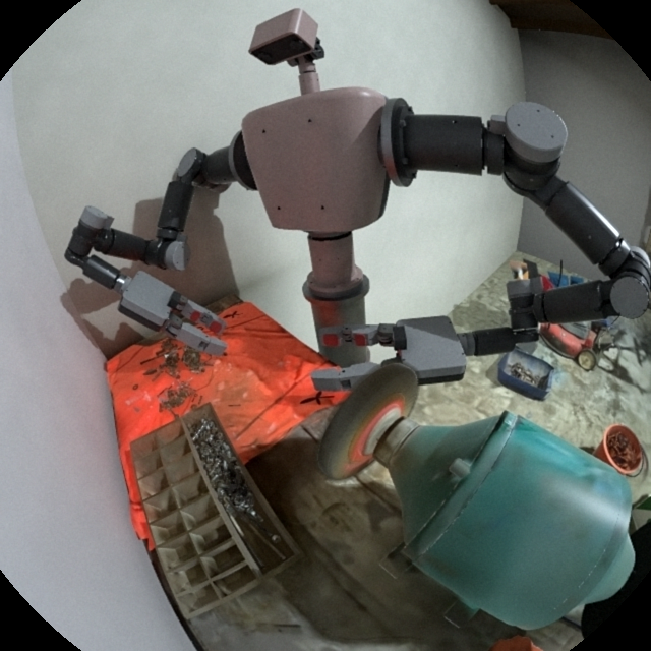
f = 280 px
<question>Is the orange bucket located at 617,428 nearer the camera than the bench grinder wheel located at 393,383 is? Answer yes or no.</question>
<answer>No</answer>
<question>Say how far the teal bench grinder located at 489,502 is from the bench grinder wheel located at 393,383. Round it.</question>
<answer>15 centimeters</answer>
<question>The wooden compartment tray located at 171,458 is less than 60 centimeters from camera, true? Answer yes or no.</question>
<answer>Yes</answer>
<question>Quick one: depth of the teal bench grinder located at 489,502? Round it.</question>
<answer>14 centimeters</answer>
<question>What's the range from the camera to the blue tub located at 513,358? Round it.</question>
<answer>173 centimeters</answer>
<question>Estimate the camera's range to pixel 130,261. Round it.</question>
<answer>69 centimeters</answer>
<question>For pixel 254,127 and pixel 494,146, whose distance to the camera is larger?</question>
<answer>Pixel 254,127</answer>
